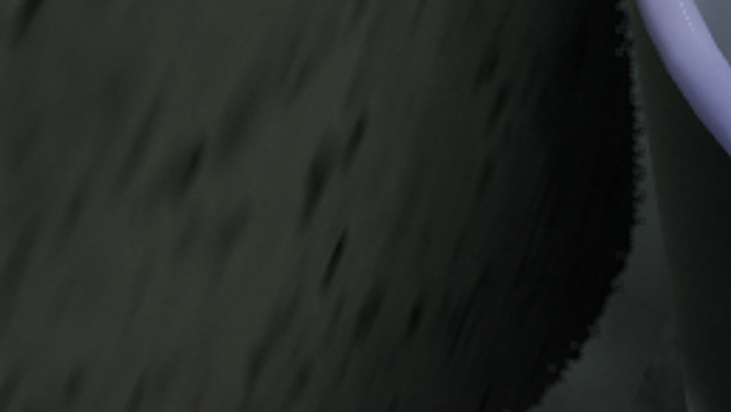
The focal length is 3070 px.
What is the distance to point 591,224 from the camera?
0.29 metres

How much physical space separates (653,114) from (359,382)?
31mm

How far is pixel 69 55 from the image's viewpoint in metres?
0.17

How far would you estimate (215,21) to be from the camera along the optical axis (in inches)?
7.45

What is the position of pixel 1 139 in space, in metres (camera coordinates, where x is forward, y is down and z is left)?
(0.166, -0.004, 0.019)

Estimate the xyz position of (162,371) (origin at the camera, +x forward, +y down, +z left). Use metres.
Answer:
(0.197, 0.011, 0.013)

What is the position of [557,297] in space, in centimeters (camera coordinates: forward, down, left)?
(28.4, 0.8, -1.8)

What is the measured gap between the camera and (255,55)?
7.75 inches

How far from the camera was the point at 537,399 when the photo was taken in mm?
287

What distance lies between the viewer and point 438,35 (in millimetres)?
230

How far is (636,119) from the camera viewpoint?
0.29m

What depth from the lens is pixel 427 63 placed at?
0.23 m

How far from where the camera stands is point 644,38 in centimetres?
22.7
